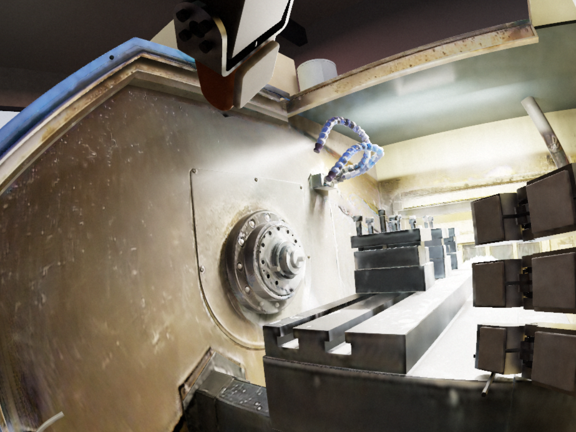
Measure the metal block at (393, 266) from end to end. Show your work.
Actual size ≈ 7.5 cm
Opposite edges: (390, 231), (396, 292)
Size in the image = sqrt((396 - 390)^2 + (292 - 231)^2) = 61 px
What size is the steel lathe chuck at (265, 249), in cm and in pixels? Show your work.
Actual size ≈ 19.3 cm
Opposite edges: (265, 209), (265, 313)
Size in the image = 313 - 209 = 104 px
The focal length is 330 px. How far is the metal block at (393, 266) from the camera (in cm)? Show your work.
Distance from the camera = focal length * actual size / size in the image = 330 * 7.5 / 61 = 40.6 cm
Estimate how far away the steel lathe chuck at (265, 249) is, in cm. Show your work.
Distance from the camera = focal length * actual size / size in the image = 330 * 19.3 / 104 = 61.2 cm
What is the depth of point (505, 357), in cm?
15.2
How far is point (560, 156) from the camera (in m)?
0.589
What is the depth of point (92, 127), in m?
0.401
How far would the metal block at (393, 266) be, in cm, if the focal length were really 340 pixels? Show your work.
Distance from the camera = focal length * actual size / size in the image = 340 * 7.5 / 61 = 41.8 cm
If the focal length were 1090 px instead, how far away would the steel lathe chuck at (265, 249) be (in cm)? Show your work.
Distance from the camera = focal length * actual size / size in the image = 1090 * 19.3 / 104 = 202.3 cm
